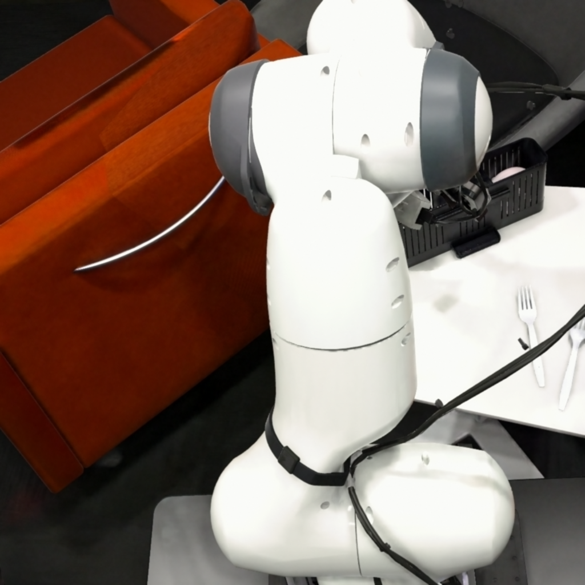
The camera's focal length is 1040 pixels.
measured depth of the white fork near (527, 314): 5.0 ft
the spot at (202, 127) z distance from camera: 5.6 ft
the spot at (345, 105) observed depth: 2.5 ft
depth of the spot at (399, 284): 2.5 ft
